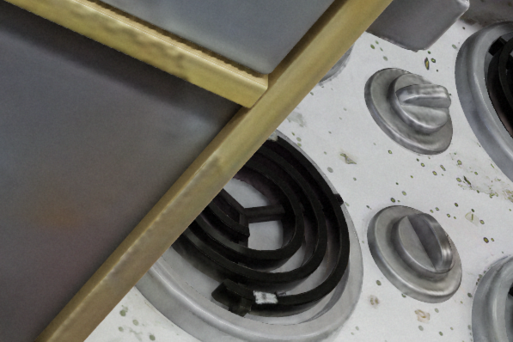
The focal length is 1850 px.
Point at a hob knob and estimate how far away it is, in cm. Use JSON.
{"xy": [419, 102], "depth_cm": 94.3}
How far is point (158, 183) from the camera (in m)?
0.648
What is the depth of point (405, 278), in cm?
87.0
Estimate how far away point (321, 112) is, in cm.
91.7
